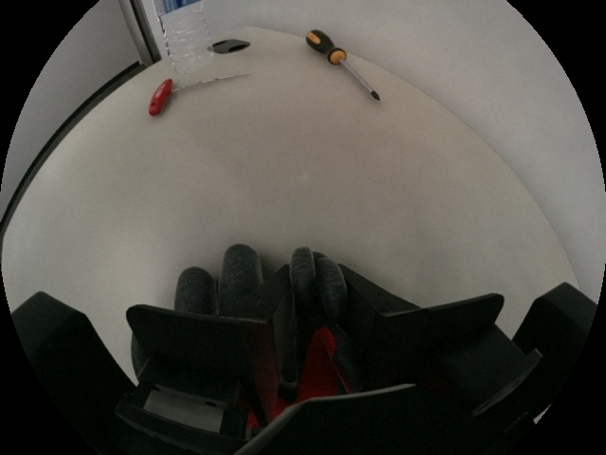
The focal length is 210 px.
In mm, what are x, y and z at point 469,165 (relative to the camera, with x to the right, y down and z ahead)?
(171, -64, 163)

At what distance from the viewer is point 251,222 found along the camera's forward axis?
0.133 meters

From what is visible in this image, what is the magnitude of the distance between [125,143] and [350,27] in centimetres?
34.5

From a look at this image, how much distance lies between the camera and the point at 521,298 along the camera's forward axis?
0.366 feet

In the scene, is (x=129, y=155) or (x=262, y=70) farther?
(x=262, y=70)

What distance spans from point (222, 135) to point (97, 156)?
0.615 ft

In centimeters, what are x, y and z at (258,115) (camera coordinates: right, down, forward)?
(-4.1, -10.4, 17.4)

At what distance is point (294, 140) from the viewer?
16.1 centimetres

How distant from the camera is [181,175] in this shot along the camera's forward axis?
147 millimetres

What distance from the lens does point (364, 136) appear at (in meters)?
0.166

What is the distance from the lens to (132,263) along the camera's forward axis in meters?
0.119

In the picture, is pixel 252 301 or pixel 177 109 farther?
pixel 177 109

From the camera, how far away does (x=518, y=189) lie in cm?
15.8

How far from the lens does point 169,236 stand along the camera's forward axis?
12.8 cm

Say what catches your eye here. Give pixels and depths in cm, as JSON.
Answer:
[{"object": "clear water bottle", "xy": [195, 45], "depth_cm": 18.0}]

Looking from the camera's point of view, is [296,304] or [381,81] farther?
[381,81]

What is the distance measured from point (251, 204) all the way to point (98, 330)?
0.552ft

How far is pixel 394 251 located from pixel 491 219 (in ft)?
0.393
